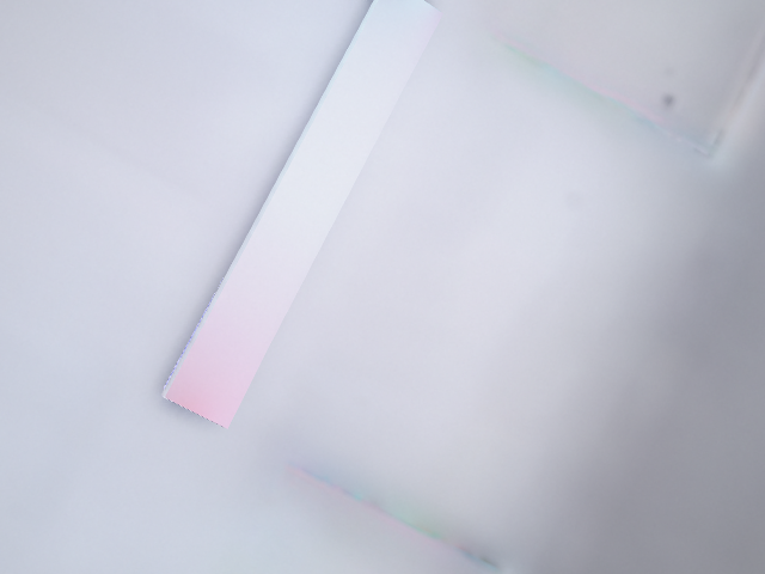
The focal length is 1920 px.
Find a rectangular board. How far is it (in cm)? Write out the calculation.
Pixel: (354, 93)
Opposite edges: (272, 188), (334, 220)
Span in pixels = √((334 - 272)² + (220 - 188)²) = 70 px
Actual span ≈ 3.9 cm
Distance from the camera = focal length · actual span / span in pixels = 1920 · 3.9 / 70 = 107.0 cm
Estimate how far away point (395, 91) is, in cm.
102.5
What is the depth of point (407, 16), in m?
1.02
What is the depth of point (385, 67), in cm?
102.1
